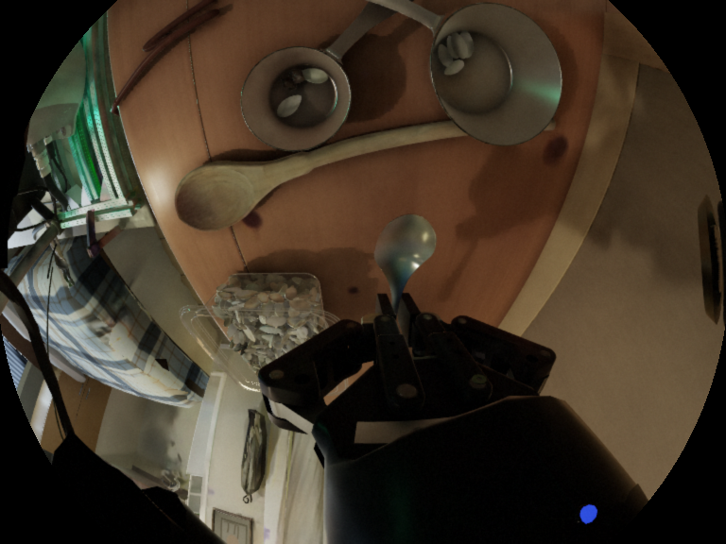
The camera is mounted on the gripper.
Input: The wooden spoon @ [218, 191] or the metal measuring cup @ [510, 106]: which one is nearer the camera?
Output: the metal measuring cup
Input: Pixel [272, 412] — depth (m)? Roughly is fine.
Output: approximately 0.08 metres
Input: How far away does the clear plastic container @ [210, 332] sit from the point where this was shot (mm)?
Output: approximately 205 millimetres
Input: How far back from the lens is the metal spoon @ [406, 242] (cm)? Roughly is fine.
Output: approximately 14 centimetres
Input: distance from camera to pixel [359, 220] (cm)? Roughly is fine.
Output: approximately 20 centimetres
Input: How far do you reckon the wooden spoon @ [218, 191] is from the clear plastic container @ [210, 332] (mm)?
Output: approximately 131 millimetres
